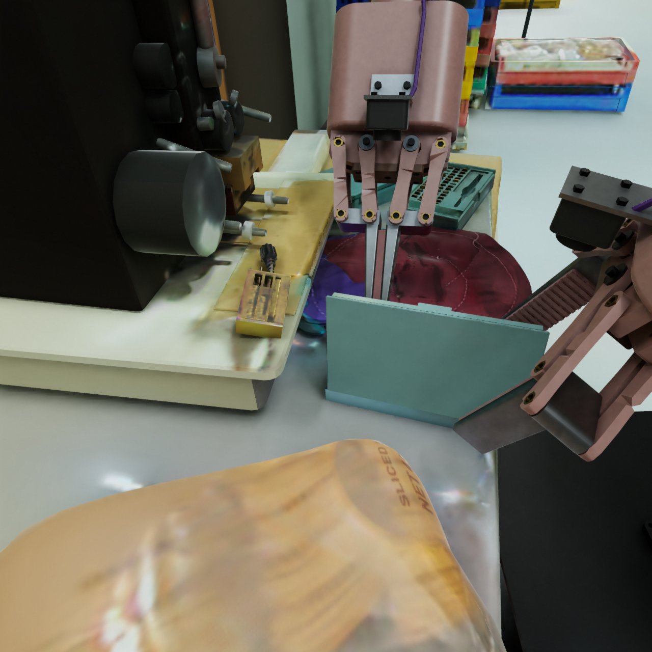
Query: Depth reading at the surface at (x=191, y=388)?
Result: approx. 12.5 in
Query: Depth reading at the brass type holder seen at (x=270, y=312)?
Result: approx. 11.6 in
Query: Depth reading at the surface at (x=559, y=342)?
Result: approx. 8.1 in
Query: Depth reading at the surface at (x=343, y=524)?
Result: approx. 7.1 in
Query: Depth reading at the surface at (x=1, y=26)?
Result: approx. 8.8 in
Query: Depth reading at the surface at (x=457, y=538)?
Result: approx. 10.3 in
